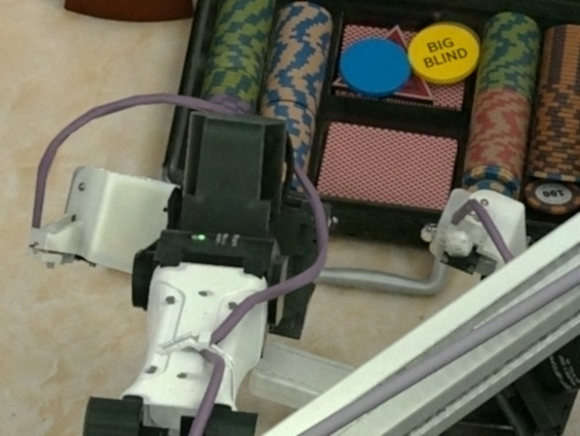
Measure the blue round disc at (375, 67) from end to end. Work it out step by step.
Real span ≈ 4.9 cm
Endpoints: (339, 67), (410, 67)
Span in the image = 410 − 339 = 71 px
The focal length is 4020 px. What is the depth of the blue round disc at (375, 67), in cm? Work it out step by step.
Distance from the camera = focal length × real span / span in the image = 4020 × 4.9 / 71 = 277.4 cm
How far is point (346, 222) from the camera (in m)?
2.719
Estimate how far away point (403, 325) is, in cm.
269.5
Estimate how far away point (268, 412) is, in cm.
265.3
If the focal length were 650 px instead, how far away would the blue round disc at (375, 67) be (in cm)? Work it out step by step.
Distance from the camera = focal length × real span / span in the image = 650 × 4.9 / 71 = 44.9 cm
